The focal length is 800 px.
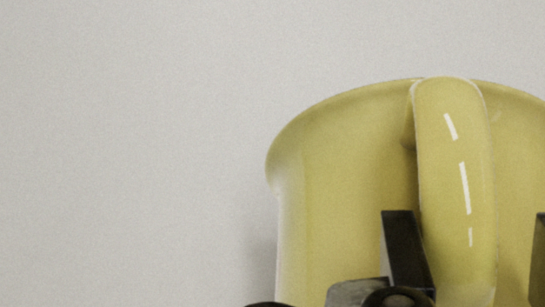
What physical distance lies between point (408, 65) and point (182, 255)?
0.409ft

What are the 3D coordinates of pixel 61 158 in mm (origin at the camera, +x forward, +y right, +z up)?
(314, -81, -2)

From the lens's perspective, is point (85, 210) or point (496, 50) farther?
point (496, 50)

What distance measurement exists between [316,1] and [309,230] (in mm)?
174

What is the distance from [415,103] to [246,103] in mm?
161

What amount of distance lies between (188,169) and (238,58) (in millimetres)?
58

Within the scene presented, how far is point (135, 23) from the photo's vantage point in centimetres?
35.2

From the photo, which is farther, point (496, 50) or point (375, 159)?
point (496, 50)

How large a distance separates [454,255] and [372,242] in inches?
1.49

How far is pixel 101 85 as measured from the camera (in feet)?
1.094

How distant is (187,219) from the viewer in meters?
0.296

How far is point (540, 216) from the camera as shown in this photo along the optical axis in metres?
0.161

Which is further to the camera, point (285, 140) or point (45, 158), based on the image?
point (45, 158)

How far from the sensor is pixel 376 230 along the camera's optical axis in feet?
0.632

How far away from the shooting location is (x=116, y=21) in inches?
13.92

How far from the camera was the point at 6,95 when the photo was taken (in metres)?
0.332

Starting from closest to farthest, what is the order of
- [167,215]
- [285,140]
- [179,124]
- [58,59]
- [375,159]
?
[375,159] < [285,140] < [167,215] < [179,124] < [58,59]

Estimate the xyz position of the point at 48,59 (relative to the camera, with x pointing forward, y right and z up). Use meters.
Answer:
(0.342, -0.093, 0.039)

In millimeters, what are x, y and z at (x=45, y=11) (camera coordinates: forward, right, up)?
(358, -98, 61)

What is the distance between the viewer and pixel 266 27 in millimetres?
349

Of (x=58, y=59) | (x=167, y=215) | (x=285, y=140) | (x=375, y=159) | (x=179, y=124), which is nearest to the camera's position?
(x=375, y=159)

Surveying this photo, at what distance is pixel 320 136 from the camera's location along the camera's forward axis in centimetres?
21.8
